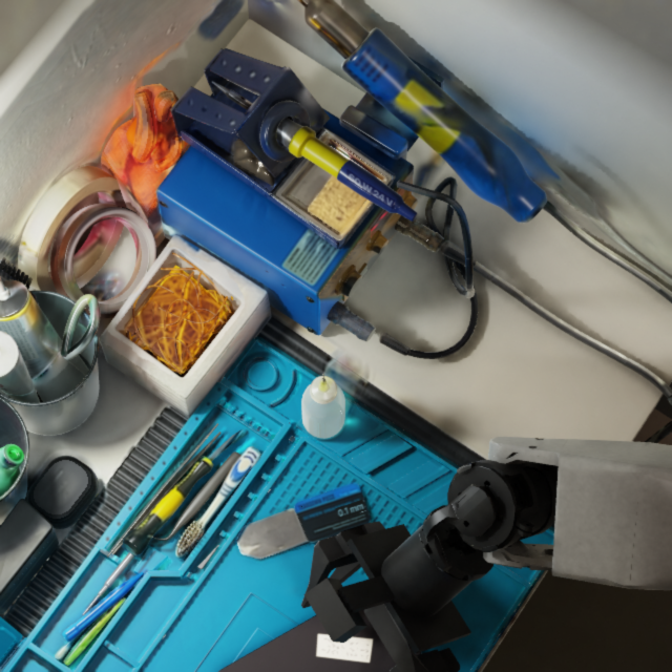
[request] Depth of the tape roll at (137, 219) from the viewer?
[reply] 1.91 m.
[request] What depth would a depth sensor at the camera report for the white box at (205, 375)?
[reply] 1.87 m.
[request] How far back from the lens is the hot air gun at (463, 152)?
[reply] 1.88 m.
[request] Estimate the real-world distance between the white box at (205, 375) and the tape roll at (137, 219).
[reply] 0.15 m.
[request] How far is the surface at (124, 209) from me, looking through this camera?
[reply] 1.90 m.
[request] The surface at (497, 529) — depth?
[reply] 1.66 m.
